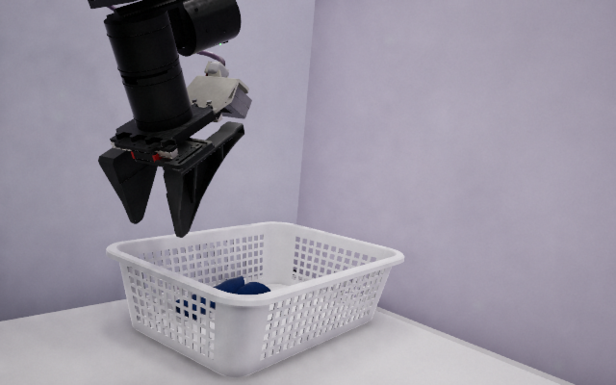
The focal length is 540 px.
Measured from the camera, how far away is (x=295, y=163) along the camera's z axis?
1031mm

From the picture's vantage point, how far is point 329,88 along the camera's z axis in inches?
38.69

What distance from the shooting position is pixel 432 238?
2.732ft

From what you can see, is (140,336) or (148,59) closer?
(148,59)

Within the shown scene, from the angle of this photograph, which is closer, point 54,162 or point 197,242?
point 54,162

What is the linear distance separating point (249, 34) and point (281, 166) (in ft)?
0.802

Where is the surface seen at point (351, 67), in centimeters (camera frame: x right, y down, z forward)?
(7.6, -21.7, 94.2)

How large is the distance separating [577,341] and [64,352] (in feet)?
2.031

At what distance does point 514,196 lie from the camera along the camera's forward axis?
73.6 cm

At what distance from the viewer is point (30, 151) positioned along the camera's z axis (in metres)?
0.710

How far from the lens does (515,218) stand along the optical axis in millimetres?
736

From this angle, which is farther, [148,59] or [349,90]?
[349,90]

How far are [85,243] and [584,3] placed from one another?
736 millimetres

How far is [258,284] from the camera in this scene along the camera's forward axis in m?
0.839

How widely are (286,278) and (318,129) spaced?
0.929 feet

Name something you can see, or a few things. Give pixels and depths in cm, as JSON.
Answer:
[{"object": "white plastic basket", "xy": [274, 332], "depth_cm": 71.6}]

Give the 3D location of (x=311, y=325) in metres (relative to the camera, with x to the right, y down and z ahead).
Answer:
(0.004, 0.163, 0.664)

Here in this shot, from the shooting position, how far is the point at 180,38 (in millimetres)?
521
